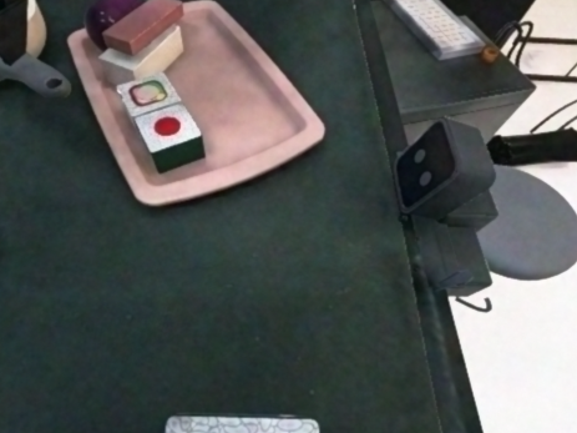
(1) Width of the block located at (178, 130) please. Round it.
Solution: Approx. 0.04 meters
